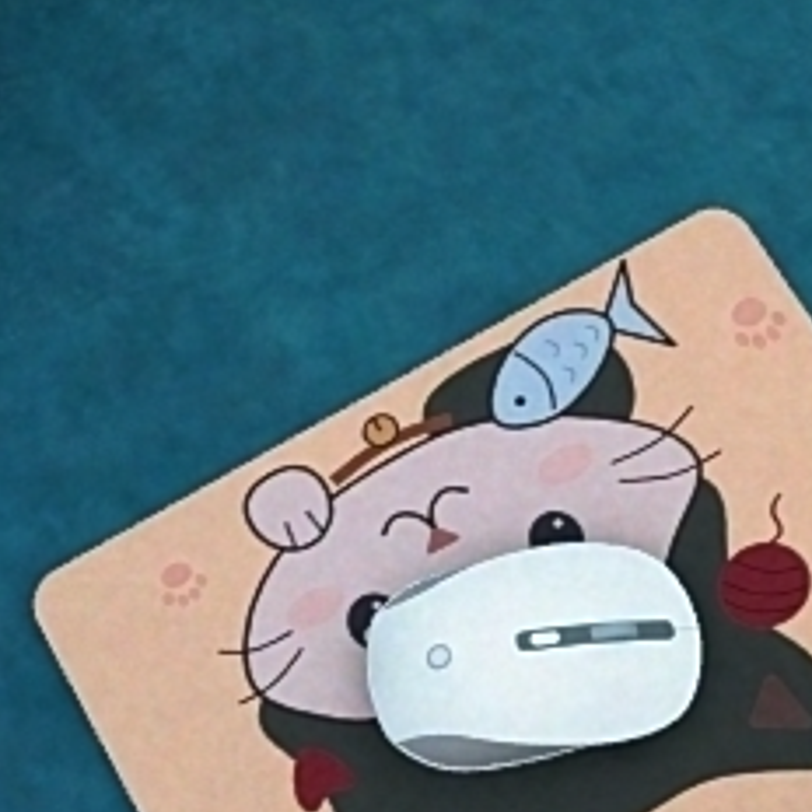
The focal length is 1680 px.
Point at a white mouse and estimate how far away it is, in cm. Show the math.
Position in the image: (628, 642)
Endpoints: (371, 692), (696, 617)
Size in the image = √((696 - 371)² + (692 - 617)²) = 334 px
Real size ≈ 9.9 cm
Depth = focal length × real size / size in the image = 1680 × 9.9 / 334 = 49.8 cm
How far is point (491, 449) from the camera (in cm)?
52.6
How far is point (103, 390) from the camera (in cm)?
53.7
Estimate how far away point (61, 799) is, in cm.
50.2
